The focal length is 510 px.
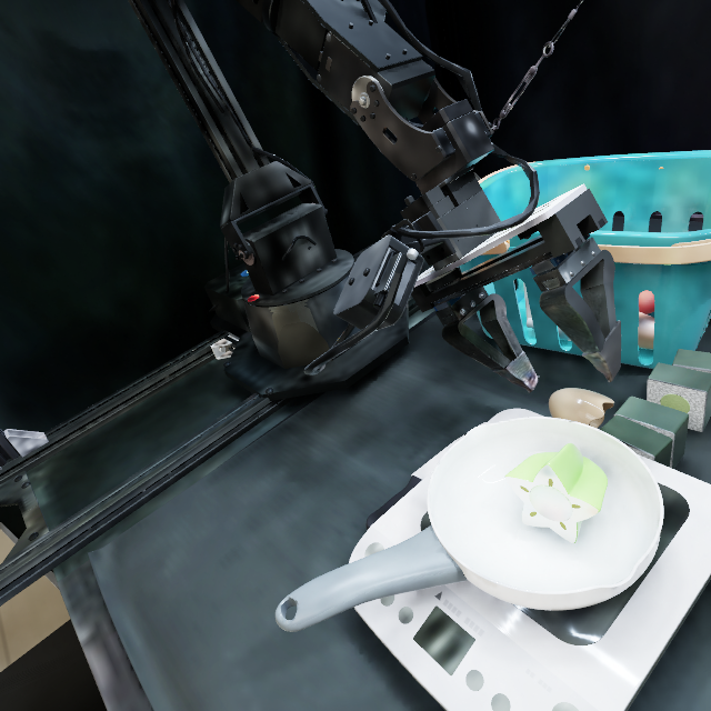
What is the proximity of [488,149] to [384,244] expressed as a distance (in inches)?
3.67

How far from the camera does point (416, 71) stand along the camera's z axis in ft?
1.04

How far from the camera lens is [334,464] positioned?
0.42m

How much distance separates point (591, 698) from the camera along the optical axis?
0.711 feet

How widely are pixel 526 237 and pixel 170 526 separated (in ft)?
1.14

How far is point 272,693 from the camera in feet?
0.93

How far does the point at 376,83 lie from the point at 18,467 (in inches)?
20.13

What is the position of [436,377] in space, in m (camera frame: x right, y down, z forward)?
(0.077, 0.021, 0.488)

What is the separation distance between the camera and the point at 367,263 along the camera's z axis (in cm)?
30.2

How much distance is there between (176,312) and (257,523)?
13.68 inches

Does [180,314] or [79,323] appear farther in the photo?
[180,314]

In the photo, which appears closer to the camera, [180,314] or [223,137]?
[223,137]

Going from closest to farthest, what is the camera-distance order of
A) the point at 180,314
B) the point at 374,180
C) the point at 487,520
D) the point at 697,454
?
1. the point at 487,520
2. the point at 697,454
3. the point at 180,314
4. the point at 374,180

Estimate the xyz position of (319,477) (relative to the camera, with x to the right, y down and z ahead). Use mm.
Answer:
(-29, 99, 416)

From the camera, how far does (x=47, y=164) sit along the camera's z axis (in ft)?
1.65

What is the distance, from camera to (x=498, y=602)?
26.0 centimetres

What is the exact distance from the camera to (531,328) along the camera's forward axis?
51.1cm

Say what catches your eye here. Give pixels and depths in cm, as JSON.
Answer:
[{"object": "green food", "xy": [546, 484], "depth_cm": 26.7}, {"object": "white toy frying pan", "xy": [539, 560], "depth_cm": 27.0}]
